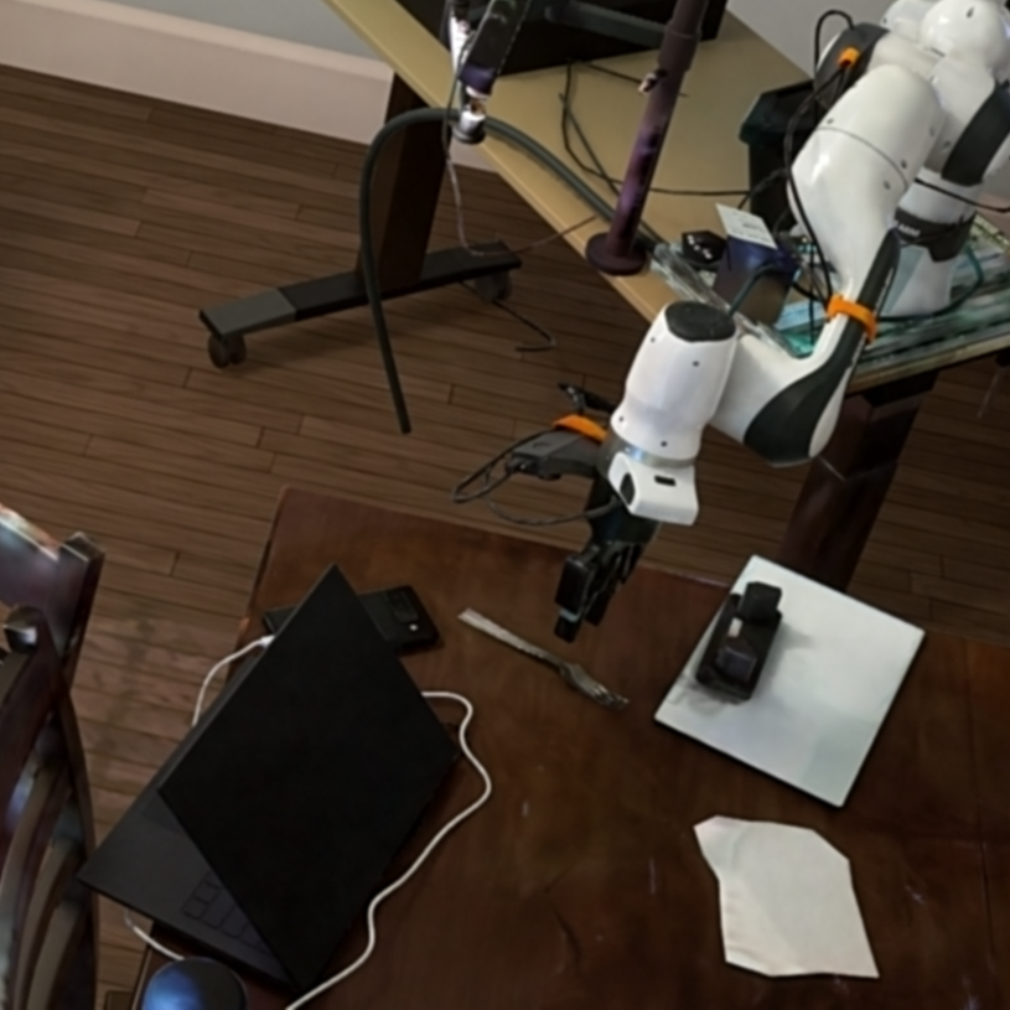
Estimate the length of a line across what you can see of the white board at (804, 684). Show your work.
True size ≈ 19.9 cm
Edge pixels: (703, 636), (882, 721)
Apparent size = √((882 - 703)² + (721 - 636)²) = 198 px
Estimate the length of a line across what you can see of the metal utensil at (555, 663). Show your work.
True size ≈ 18.8 cm
Edge pixels: (466, 609), (619, 703)
Apparent size = √((619 - 466)² + (703 - 609)²) = 180 px
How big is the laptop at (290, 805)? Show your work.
True size ≈ 32.9 cm
Edge pixels: (187, 937), (402, 665)
Apparent size = √((402 - 187)² + (937 - 665)²) = 347 px
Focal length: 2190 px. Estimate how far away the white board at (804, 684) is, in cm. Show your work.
Distance = focal length × true size / apparent size = 2190 × 19.9 / 198 = 220.1 cm
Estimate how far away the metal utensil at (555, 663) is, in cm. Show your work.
Distance = focal length × true size / apparent size = 2190 × 18.8 / 180 = 228.7 cm
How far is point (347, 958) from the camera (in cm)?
189.4
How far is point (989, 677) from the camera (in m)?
2.31
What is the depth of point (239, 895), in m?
1.81
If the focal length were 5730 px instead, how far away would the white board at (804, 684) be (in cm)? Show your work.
Distance = focal length × true size / apparent size = 5730 × 19.9 / 198 = 575.9 cm
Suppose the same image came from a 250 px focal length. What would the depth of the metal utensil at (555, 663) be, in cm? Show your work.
Distance = focal length × true size / apparent size = 250 × 18.8 / 180 = 26.1 cm
